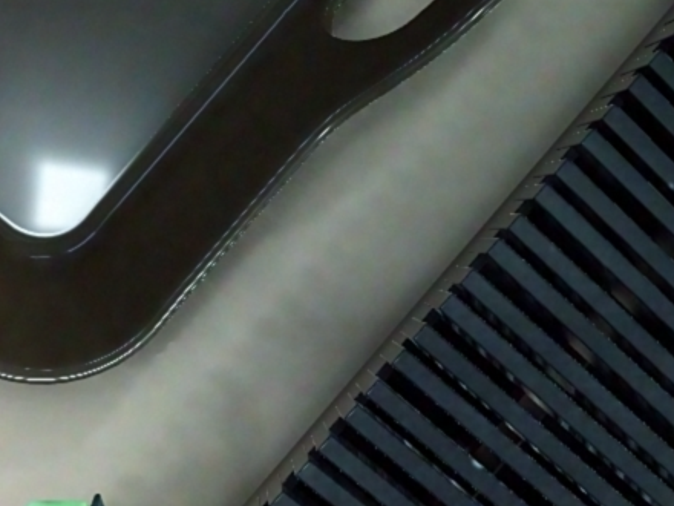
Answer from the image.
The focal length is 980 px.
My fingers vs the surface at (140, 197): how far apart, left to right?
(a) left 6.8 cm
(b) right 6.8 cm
a
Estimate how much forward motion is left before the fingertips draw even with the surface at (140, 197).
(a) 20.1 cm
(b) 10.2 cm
b
